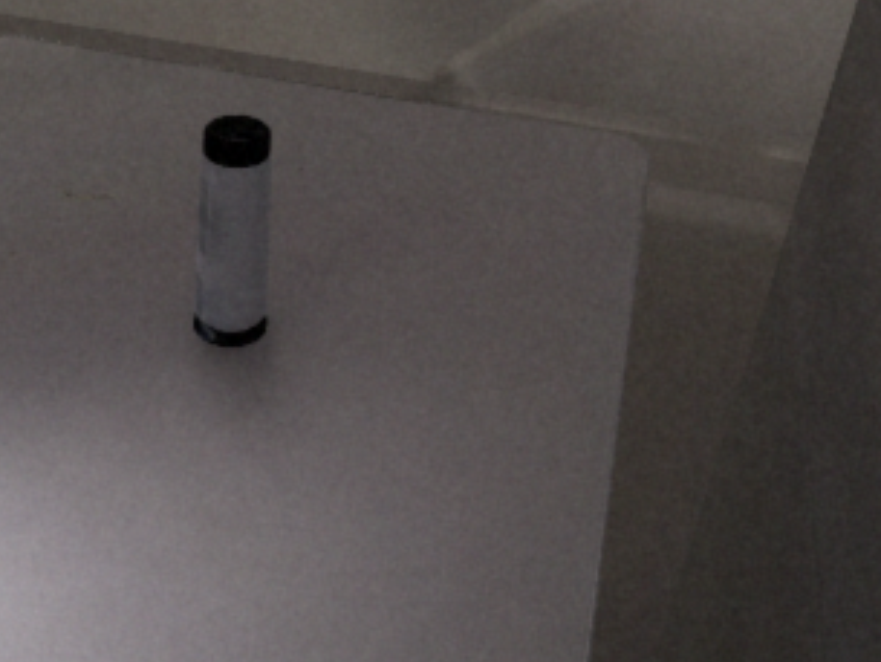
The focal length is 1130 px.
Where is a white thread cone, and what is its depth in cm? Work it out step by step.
Location: (220, 304)
Edges: (196, 230), (268, 232)
Apparent size = √((268 - 196)² + (232 - 230)²) = 72 px
True size ≈ 3.9 cm
Depth = focal length × true size / apparent size = 1130 × 3.9 / 72 = 61.2 cm
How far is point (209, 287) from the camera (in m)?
0.626
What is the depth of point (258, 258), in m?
0.618
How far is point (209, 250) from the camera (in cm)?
61.3
